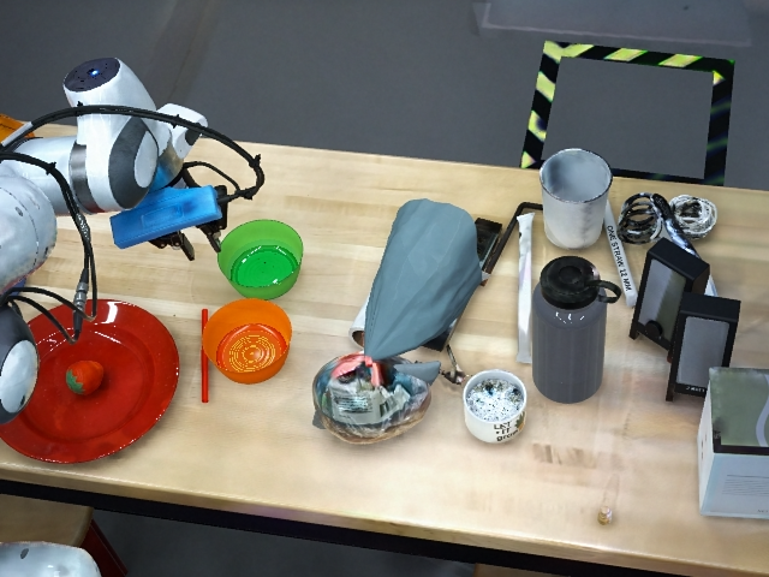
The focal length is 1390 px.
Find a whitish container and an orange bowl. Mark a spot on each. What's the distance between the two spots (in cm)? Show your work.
Whitish container: pixel (571, 171), depth ≈ 193.2 cm
Orange bowl: pixel (257, 325), depth ≈ 189.6 cm
Difference across the image ≈ 48.3 cm
Depth difference = 193.2 - 189.6 = 3.6 cm
Distance = √(difference across the image² + depth difference²) = √(48.3² + 3.6²) = 48.4 cm
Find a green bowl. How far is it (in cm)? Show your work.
Position in the image: (274, 272)
Opposite edges: (217, 260), (301, 260)
Apparent span = 301 - 217 = 84 px
Physical span ≈ 11.8 cm
Distance from the camera = focal length · physical span / apparent span = 1390 · 11.8 / 84 = 195.3 cm
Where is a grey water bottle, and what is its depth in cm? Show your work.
Position in the image: (556, 368)
Opposite edges: (532, 342), (604, 346)
Apparent span = √((604 - 532)² + (346 - 342)²) = 72 px
Physical span ≈ 8.9 cm
Distance from the camera = focal length · physical span / apparent span = 1390 · 8.9 / 72 = 171.8 cm
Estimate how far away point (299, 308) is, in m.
1.915
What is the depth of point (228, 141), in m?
1.573
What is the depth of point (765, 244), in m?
1.924
